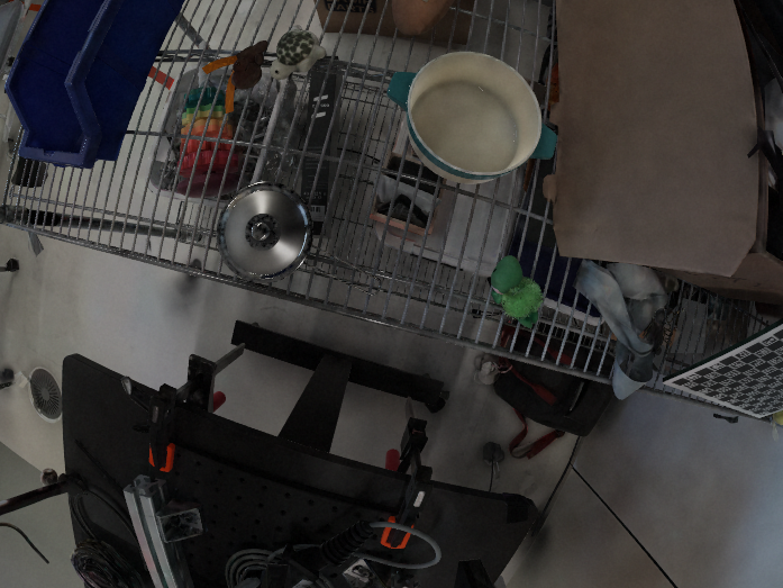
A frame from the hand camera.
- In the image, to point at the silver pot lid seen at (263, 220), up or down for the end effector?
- up
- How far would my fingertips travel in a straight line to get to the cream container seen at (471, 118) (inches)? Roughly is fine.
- approx. 15 inches
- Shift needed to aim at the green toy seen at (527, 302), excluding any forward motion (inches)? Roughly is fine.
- right by 6 inches / up by 4 inches
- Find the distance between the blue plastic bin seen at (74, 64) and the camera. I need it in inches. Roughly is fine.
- approx. 9 inches
